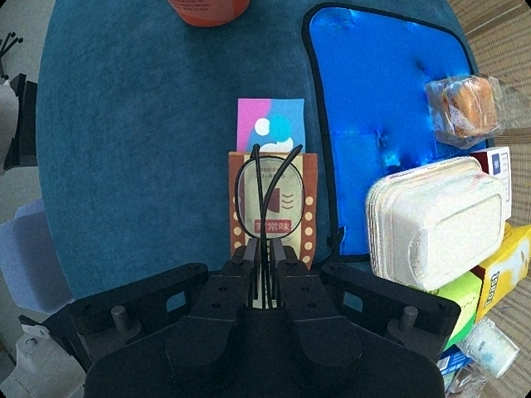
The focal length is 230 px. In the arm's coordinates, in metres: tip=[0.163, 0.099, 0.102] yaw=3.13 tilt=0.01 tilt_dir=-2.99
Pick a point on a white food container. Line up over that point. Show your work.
White food container: at (468, 214)
Spot straight below the gripper: (264, 243)
Offset right in the image ≈ 0.190 m
Offset up in the image ≈ 0.019 m
Image right, in the arm's axes = (cos(yaw), sin(yaw)) = (cos(3.13), sin(3.13)) = (-1.000, 0.012)
Image up, in the arm's axes = (-sin(yaw), cos(yaw)) = (-0.012, -1.000)
Move = offset right * image right + offset up * image up = 0.190 * (-1.000, 0.012) + 0.019 * (-0.012, -1.000) = (-0.190, -0.017) m
New position = tip + move = (0.163, 0.099) + (-0.190, -0.017) = (-0.027, 0.082) m
Length of the move = sqrt((-0.190)^2 + (-0.017)^2) = 0.191 m
Lined up before moving (within 0.02 m)? 0.191 >= 0.02, so no
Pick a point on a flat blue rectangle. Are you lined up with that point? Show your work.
Flat blue rectangle: at (356, 93)
Spot straight below the gripper: (264, 243)
Offset right in the image ≈ 0.096 m
Offset up in the image ≈ 0.136 m
Image right, in the arm's axes = (cos(yaw), sin(yaw)) = (cos(3.13), sin(3.13)) = (-1.000, 0.012)
Image up, in the arm's axes = (-sin(yaw), cos(yaw)) = (-0.012, -1.000)
Move = offset right * image right + offset up * image up = 0.096 * (-1.000, 0.012) + 0.136 * (-0.012, -1.000) = (-0.098, -0.135) m
New position = tip + move = (0.163, 0.099) + (-0.098, -0.135) = (0.065, -0.036) m
Length of the move = sqrt((-0.098)^2 + (-0.135)^2) = 0.167 m
Lined up (within 0.02 m)? 0.167 >= 0.02, so no
